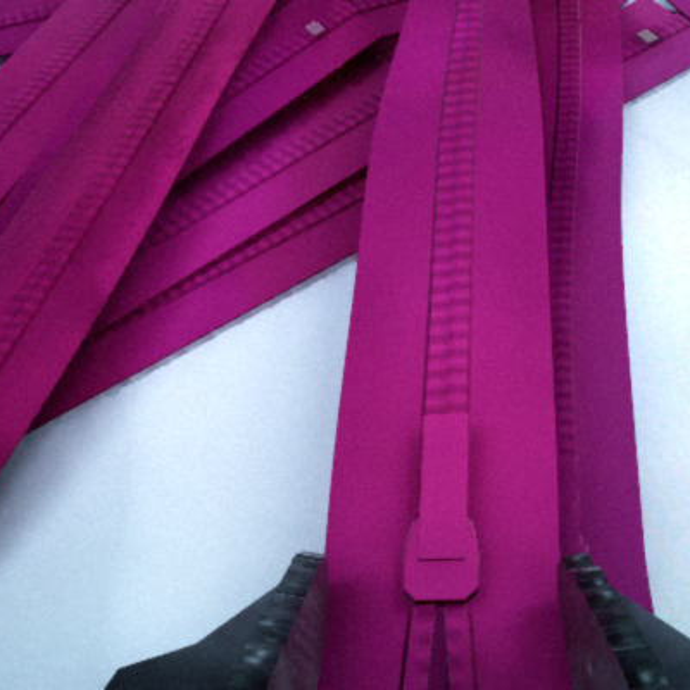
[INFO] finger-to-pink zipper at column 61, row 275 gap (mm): 103
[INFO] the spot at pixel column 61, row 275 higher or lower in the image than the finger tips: higher
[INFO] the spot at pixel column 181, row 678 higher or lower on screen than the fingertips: lower
